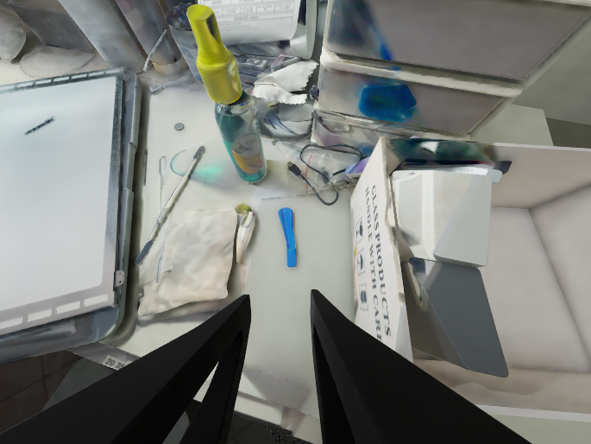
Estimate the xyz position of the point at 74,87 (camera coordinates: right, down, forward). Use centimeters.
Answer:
(-32.2, -19.5, 28.9)

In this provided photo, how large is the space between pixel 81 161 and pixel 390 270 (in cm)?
35.9

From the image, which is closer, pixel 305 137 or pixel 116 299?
pixel 116 299

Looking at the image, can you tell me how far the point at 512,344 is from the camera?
0.182m

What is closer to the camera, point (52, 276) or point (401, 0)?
point (401, 0)

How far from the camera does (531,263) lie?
0.213m

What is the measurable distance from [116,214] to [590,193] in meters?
0.483

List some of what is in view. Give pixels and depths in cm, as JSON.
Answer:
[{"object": "beige cloth", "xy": [213, 225], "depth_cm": 22.4}, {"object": "protractor", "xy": [57, 60], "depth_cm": 34.8}]

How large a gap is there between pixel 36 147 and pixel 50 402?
98.9cm

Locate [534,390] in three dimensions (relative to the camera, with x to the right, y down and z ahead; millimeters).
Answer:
(147, 104, 116)

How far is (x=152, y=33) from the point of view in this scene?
0.949 ft

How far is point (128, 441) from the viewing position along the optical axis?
2.6 centimetres

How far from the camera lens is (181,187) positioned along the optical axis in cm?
24.8

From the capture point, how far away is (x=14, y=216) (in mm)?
213

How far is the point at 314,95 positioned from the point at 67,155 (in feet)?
1.021

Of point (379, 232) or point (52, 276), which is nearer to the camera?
point (379, 232)

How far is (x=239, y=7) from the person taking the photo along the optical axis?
8.44 inches

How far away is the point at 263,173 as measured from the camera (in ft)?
0.816
